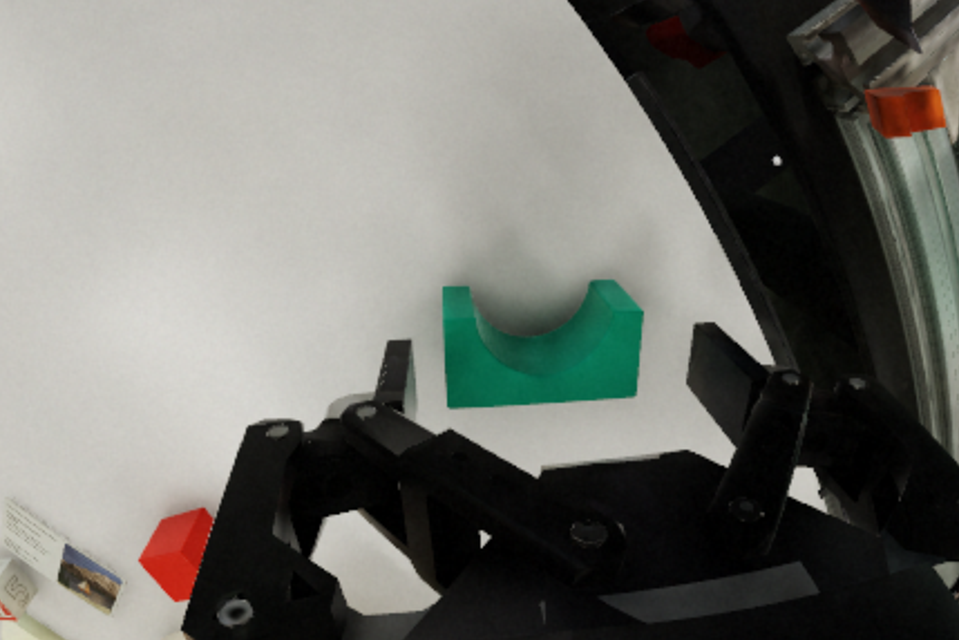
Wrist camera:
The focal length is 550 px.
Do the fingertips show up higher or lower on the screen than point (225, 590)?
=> Higher
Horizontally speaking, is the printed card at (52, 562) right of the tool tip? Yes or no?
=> No
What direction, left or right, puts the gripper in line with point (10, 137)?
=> Left
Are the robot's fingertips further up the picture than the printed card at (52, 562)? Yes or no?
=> Yes
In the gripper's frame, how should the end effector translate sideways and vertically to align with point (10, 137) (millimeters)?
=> Left 205 mm and up 76 mm
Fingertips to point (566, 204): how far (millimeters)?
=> Approximately 45 mm
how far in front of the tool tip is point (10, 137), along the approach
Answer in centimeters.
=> Approximately 2.1 cm
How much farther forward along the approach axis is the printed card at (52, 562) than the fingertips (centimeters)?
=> Approximately 1.8 cm
